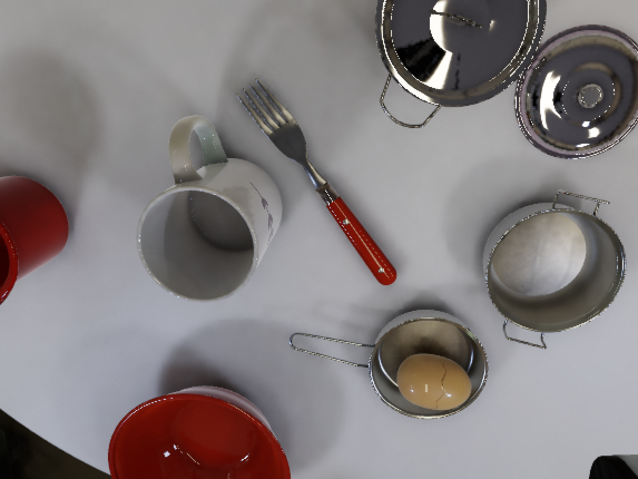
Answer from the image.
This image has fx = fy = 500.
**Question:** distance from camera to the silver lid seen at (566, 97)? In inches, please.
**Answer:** 14.0 in.

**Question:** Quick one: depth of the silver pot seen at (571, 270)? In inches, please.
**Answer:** 16.1 in.

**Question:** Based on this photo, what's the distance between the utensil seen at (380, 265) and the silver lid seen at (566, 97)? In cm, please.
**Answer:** 18.4 cm.

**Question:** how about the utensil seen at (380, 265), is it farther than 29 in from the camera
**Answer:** No.

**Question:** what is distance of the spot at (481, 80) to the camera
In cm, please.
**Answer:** 30.7 cm.

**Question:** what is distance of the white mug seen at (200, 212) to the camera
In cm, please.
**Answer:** 41.6 cm.

